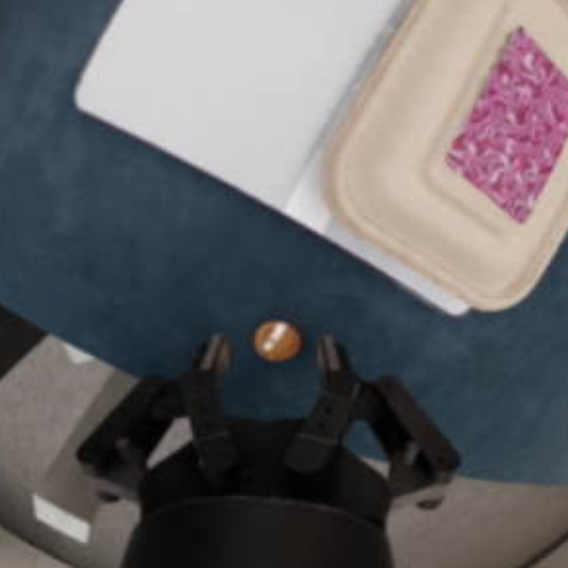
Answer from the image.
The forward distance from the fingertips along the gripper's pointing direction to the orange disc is 1.0 inches.
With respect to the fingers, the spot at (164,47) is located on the left.
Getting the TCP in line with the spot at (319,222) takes 1.1 inches right and 2.7 inches up.
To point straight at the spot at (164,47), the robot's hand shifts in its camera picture up.
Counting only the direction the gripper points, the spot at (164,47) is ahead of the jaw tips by 1.2 inches.
